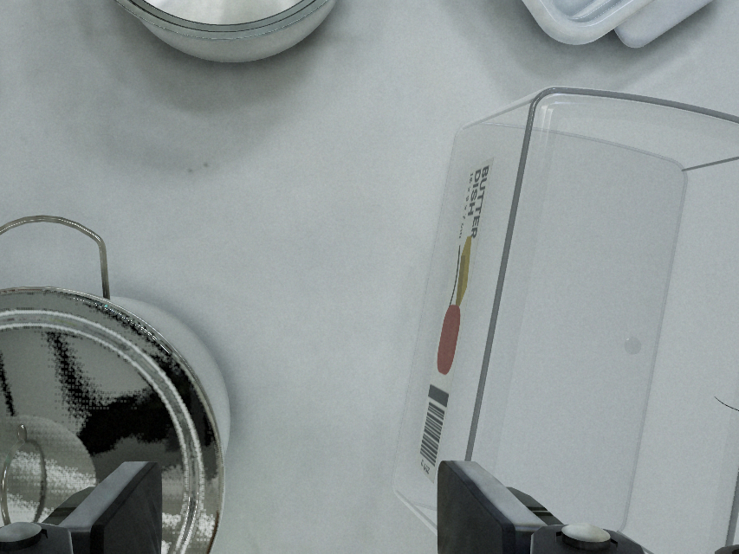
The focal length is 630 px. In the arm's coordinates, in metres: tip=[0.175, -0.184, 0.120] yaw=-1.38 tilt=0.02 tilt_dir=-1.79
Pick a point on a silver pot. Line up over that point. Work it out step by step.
Silver pot: pixel (198, 358)
Going straight down, the gripper lands at: (292, 403)
Gap right in the picture ~ -0.030 m
Gap up in the picture ~ 0.020 m
Picture right, in the arm's axes = (cos(yaw), sin(yaw)) = (cos(-1.38), sin(-1.38)) = (0.190, -0.982)
Picture up, in the arm's axes = (-sin(yaw), cos(yaw)) = (0.982, 0.190)
Move = gap right * picture right + gap up * picture up = -0.030 * (0.190, -0.982) + 0.020 * (0.982, 0.190) = (0.014, 0.033) m
Target = tip + move = (0.175, -0.184) + (0.014, 0.033) = (0.189, -0.151) m
Distance to move = sqrt(0.014**2 + 0.033**2) = 0.036 m
Lined up before the move (within 0.02 m)? 0.036 >= 0.02, so no
